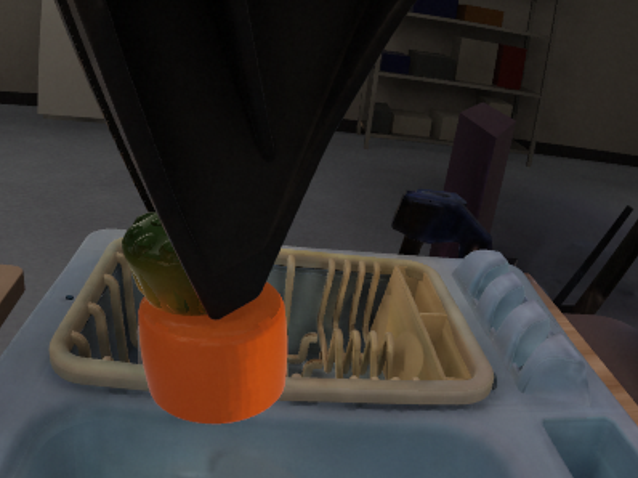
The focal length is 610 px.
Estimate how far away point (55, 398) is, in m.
0.192
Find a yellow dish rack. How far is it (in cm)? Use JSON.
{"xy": [419, 302], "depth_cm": 33.8}
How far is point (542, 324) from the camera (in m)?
0.270
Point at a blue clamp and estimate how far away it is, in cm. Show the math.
Location: (452, 223)
Endpoints: (391, 221), (482, 225)
Apparent span = √((482 - 391)² + (225 - 221)²) = 91 px
Real span ≈ 8.2 cm
Distance from the camera = focal length × real span / apparent span = 610 × 8.2 / 91 = 55.0 cm
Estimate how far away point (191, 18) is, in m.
0.096
